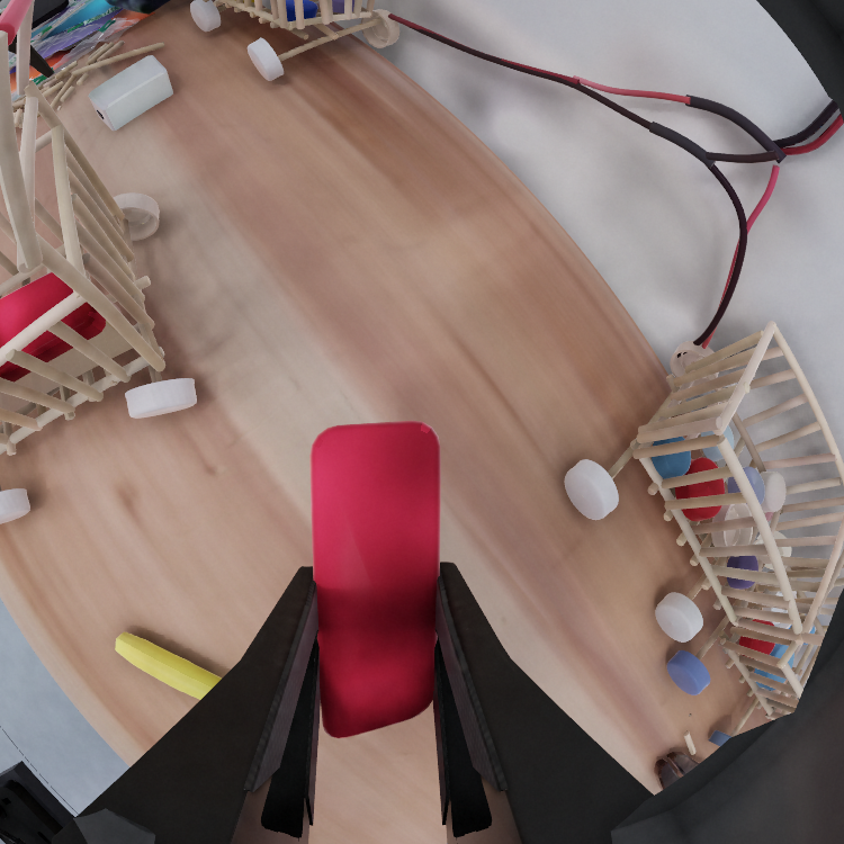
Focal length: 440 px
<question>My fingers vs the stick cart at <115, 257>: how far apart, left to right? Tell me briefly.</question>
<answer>About 103 mm left, I think.</answer>
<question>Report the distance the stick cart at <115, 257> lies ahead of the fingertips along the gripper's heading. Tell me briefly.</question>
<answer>Still 92 mm.</answer>
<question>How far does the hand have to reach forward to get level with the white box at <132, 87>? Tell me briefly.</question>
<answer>207 mm from the fingertips.</answer>
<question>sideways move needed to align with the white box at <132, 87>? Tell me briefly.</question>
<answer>152 mm left or so.</answer>
